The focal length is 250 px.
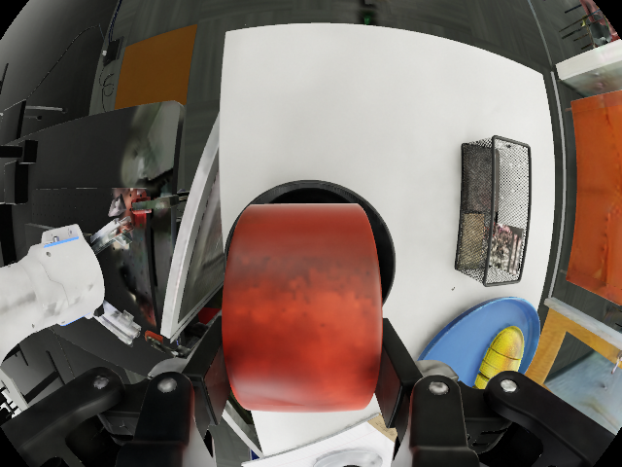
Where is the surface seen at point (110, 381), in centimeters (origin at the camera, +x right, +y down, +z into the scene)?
(-5.0, 3.7, 4.1)

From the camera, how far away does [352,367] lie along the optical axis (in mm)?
68

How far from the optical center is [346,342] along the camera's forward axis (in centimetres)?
6.8

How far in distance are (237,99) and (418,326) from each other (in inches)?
13.24

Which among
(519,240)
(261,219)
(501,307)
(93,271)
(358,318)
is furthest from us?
(93,271)

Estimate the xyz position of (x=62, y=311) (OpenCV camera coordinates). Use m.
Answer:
(-0.388, 0.122, 0.243)

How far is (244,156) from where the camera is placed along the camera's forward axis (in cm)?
24.7

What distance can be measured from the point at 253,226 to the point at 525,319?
1.392 feet

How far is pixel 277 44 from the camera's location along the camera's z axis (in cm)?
22.4

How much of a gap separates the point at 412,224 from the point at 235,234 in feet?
0.72

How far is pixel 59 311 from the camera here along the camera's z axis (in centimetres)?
23.7

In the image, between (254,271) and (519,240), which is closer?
(254,271)

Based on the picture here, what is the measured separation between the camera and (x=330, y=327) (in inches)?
2.70

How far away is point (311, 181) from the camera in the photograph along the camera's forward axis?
165mm

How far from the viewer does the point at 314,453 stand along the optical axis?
318 millimetres

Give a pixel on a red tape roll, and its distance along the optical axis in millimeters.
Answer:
(314, 290), 72 millimeters

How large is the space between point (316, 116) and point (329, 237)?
0.20 metres

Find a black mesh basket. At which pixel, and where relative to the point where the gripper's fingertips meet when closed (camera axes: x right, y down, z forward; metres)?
(489, 242), offset (0.172, -0.032, 0.104)

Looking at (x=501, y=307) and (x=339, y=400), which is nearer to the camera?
(x=339, y=400)
